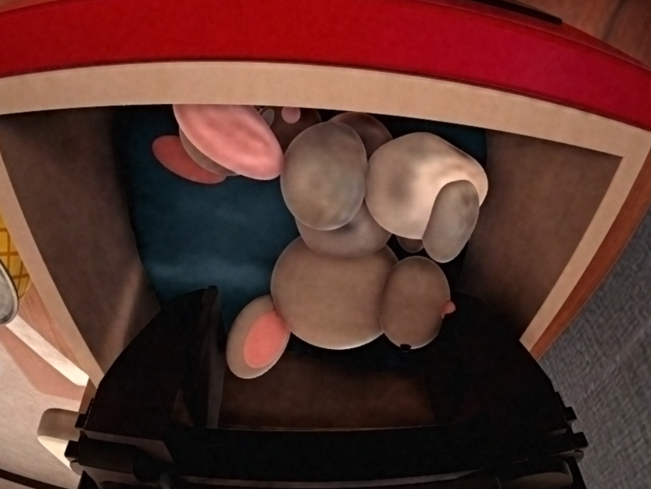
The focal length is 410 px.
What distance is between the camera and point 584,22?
0.374ft

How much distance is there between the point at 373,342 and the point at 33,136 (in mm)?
111

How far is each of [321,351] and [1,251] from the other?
0.12 meters

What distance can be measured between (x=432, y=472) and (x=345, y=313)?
0.04 metres

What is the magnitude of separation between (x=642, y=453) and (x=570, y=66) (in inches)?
8.60

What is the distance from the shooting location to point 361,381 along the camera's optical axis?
13.3 centimetres

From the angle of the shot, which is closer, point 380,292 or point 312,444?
point 312,444

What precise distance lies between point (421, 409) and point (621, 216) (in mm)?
147

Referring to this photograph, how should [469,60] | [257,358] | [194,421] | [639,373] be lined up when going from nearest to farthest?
1. [469,60]
2. [194,421]
3. [257,358]
4. [639,373]

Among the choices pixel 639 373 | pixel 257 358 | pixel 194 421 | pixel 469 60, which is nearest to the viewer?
pixel 469 60

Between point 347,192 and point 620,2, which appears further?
point 620,2

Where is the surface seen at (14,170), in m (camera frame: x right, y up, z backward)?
(-0.051, 0.012, -0.054)

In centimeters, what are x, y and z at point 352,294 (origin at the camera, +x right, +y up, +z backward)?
(0.6, -1.1, -8.6)

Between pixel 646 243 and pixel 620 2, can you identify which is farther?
pixel 646 243

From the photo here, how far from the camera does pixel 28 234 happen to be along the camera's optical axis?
2.38 inches

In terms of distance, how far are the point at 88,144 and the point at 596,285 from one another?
0.838ft

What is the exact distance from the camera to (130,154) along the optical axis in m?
0.10

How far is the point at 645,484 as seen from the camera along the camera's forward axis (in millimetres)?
144

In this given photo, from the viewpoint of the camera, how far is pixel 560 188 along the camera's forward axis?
74mm

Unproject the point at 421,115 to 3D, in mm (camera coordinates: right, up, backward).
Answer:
(13, 17, -51)

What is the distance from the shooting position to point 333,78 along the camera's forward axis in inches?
1.86

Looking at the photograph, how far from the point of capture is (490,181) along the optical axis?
4.16 inches

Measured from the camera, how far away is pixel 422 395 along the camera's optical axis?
0.13 m
